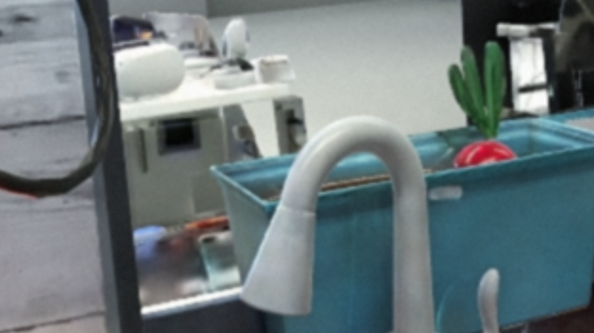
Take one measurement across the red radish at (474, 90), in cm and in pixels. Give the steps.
Real size ≈ 3.9 cm
Opposite edges: (451, 90), (504, 90)
Size in pixels = 504 − 451 = 53 px
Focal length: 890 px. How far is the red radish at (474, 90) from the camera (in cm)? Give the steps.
Depth = focal length × real size / size in pixels = 890 × 3.9 / 53 = 65.5 cm
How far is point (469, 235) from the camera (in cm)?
57.5
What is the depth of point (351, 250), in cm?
54.3
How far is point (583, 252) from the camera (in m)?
0.618
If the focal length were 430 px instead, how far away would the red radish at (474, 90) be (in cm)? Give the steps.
Depth = focal length × real size / size in pixels = 430 × 3.9 / 53 = 31.6 cm
